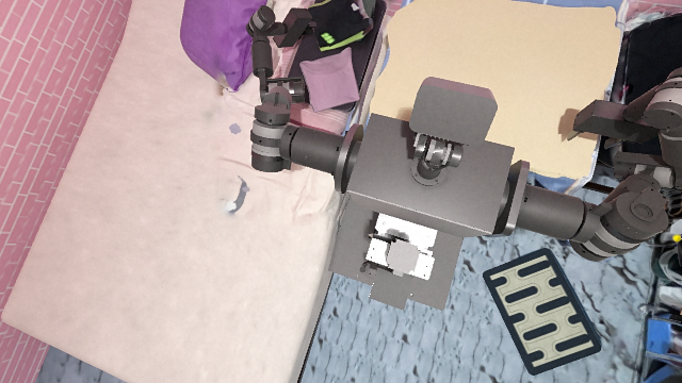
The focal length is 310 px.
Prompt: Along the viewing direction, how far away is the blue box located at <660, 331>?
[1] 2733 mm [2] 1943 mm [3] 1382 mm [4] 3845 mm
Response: [3] 1382 mm

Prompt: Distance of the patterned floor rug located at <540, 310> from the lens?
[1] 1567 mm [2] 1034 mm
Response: [1] 1567 mm

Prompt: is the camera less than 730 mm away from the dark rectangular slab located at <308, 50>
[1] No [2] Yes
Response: [1] No

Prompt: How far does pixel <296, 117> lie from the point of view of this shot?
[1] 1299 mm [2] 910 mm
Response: [1] 1299 mm

